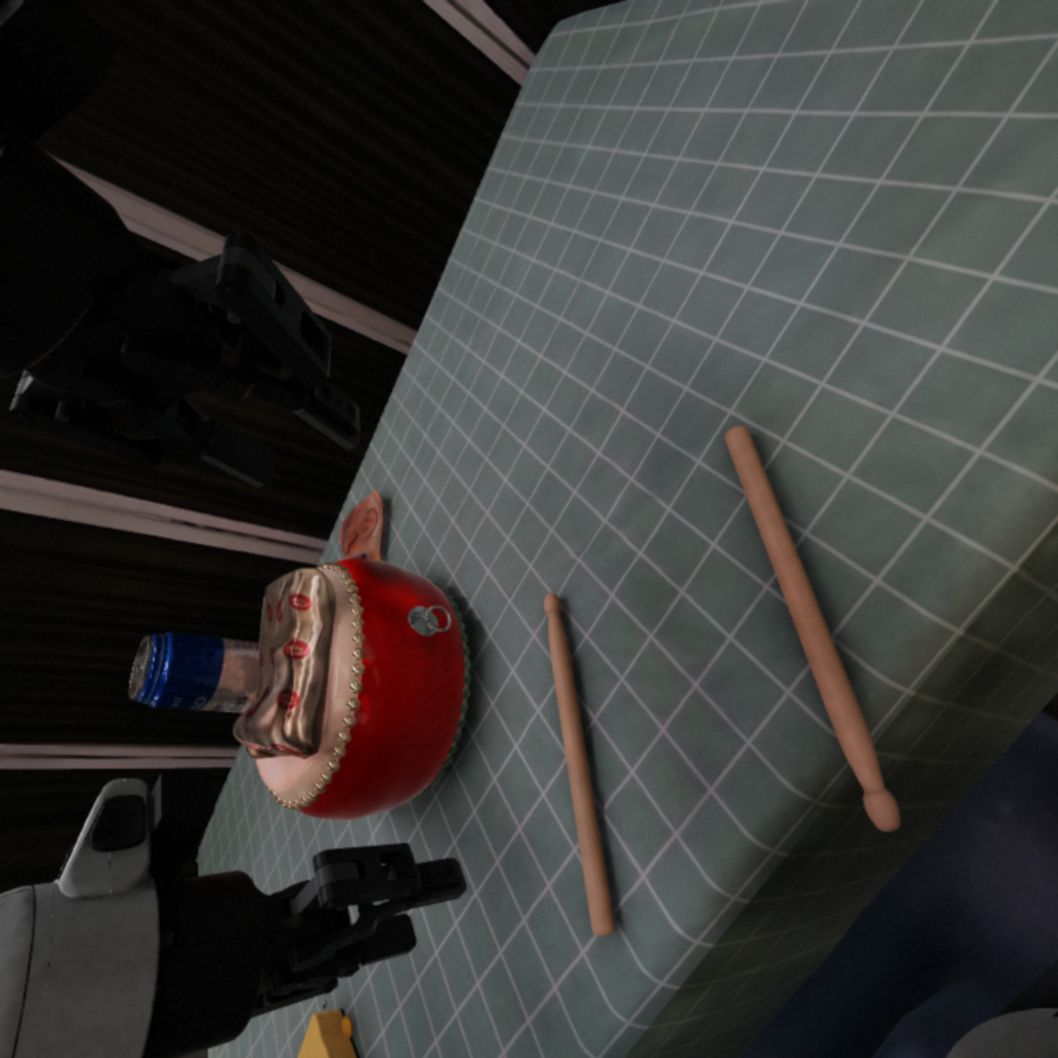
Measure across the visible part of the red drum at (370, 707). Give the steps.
Actual span ≈ 21.9 cm
Endpoints: (336, 819), (412, 572)
Span in pixels = √((412 − 336)² + (819 − 572)²) = 258 px
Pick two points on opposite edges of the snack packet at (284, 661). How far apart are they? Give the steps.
Actual span ≈ 14.9 cm
Endpoints: (274, 757), (295, 570)
Span in pixels = √((295 − 274)² + (757 − 570)²) = 188 px
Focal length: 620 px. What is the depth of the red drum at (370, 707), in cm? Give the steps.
Depth = focal length × actual span / span in pixels = 620 × 21.9 / 258 = 52.6 cm
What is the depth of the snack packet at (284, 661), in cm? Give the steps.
Depth = focal length × actual span / span in pixels = 620 × 14.9 / 188 = 49.1 cm
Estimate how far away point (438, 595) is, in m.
0.585
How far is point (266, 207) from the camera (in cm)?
91.6
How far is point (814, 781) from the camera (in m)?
0.331
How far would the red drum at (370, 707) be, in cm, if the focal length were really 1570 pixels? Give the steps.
Depth = focal length × actual span / span in pixels = 1570 × 21.9 / 258 = 133.3 cm
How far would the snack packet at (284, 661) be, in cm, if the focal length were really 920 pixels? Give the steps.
Depth = focal length × actual span / span in pixels = 920 × 14.9 / 188 = 72.9 cm
